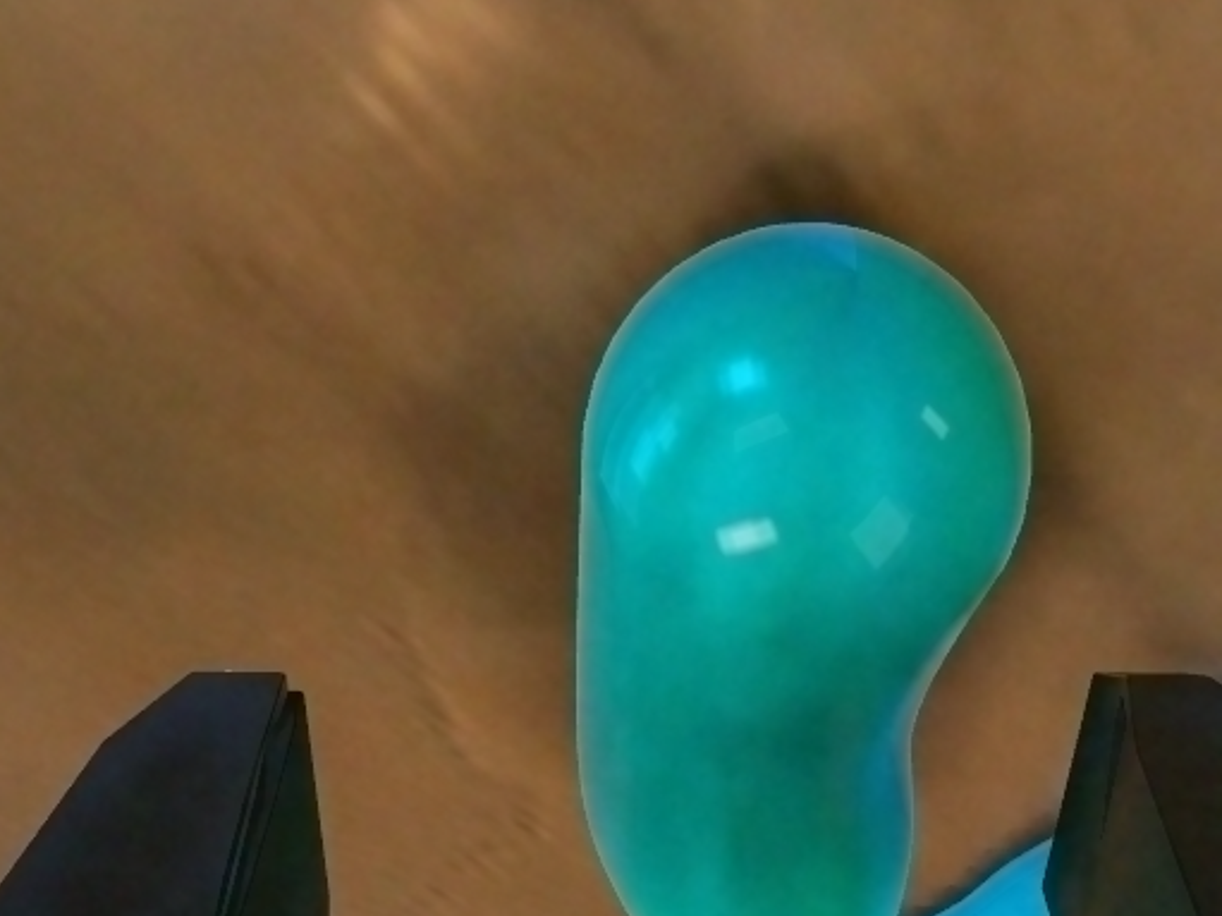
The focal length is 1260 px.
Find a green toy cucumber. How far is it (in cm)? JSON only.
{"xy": [752, 692], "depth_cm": 6.6}
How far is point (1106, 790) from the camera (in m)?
0.082
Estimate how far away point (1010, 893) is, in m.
0.121
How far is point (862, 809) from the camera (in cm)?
7.9
